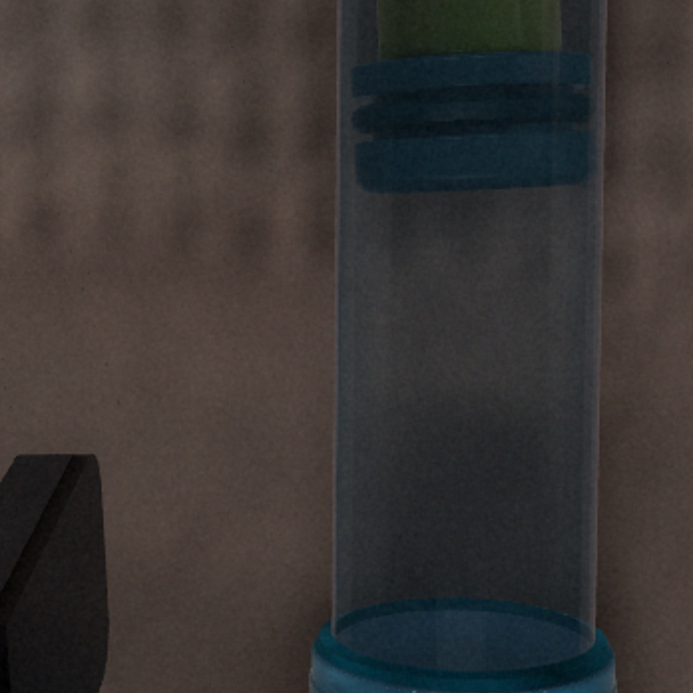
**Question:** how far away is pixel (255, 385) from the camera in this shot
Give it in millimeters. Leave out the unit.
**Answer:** 196

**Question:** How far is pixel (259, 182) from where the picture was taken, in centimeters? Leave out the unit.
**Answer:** 19.4

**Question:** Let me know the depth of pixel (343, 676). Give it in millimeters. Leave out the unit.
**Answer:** 173

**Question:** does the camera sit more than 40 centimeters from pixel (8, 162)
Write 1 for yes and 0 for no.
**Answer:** 0

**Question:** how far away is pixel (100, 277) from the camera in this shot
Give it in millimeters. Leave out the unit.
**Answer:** 195

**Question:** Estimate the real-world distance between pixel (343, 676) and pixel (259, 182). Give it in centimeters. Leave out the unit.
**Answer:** 5.7

